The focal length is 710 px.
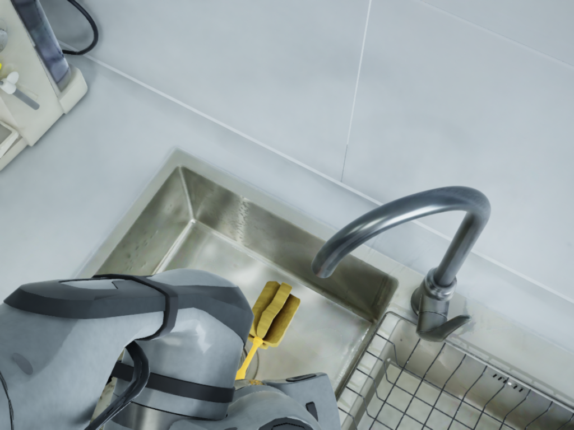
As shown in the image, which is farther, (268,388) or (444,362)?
(444,362)

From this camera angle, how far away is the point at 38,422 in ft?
1.16

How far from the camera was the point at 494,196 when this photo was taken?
88.0 centimetres

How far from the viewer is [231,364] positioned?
576 millimetres

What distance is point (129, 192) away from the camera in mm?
1050

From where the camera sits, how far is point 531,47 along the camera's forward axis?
658 mm

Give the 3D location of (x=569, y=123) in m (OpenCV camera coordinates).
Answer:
(0.282, -0.092, 0.711)

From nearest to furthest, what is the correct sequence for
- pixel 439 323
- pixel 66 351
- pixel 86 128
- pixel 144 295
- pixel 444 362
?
pixel 66 351, pixel 144 295, pixel 439 323, pixel 444 362, pixel 86 128

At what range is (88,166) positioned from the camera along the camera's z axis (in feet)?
3.51

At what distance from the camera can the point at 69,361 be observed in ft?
1.28

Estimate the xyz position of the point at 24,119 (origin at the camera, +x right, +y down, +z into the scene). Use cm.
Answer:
(-38.1, -13.9, 103.2)

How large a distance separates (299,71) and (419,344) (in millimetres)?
421

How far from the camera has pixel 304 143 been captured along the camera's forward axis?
3.351 ft

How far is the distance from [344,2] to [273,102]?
10.04 inches

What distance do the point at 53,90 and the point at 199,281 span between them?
0.61m

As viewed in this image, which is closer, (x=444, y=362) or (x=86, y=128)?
(x=444, y=362)

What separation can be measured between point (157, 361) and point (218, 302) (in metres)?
0.07
